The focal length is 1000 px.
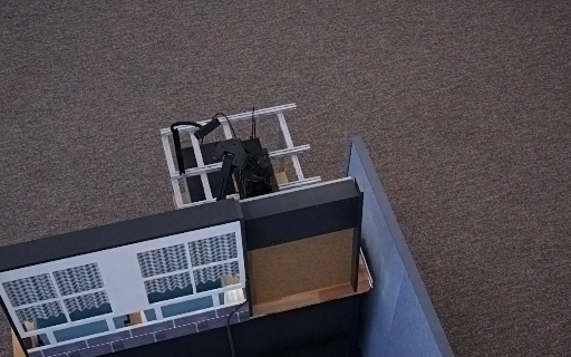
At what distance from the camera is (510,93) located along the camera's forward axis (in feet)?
14.05

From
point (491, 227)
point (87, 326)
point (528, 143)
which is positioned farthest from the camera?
point (528, 143)

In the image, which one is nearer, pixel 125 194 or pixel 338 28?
pixel 125 194

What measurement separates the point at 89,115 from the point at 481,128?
1.65 meters

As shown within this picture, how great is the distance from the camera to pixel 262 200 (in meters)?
2.70

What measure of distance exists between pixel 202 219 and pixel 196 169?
0.78m

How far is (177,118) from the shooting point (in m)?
4.23

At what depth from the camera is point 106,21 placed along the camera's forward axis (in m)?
4.60

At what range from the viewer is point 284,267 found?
294.8 cm

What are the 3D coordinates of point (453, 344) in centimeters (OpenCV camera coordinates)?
(60.1, 59.3, 355.2)

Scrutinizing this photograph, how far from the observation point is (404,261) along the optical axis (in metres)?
2.86

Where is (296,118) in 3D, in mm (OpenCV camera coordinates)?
(45, -252, 4217)

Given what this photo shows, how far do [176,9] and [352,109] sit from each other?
39.70 inches

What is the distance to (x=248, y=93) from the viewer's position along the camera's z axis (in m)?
4.31

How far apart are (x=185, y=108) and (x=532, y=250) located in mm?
1558

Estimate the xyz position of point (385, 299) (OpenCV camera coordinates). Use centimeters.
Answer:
(31.2, 37.8, 310.9)

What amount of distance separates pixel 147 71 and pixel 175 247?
184.9 cm

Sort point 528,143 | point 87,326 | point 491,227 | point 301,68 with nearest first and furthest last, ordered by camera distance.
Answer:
point 87,326 < point 491,227 < point 528,143 < point 301,68

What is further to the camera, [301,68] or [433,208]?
[301,68]

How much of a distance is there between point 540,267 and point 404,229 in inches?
21.06

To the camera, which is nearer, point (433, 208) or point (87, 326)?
point (87, 326)

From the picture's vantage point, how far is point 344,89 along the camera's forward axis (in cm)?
431.3

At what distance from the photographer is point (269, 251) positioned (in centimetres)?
286.1
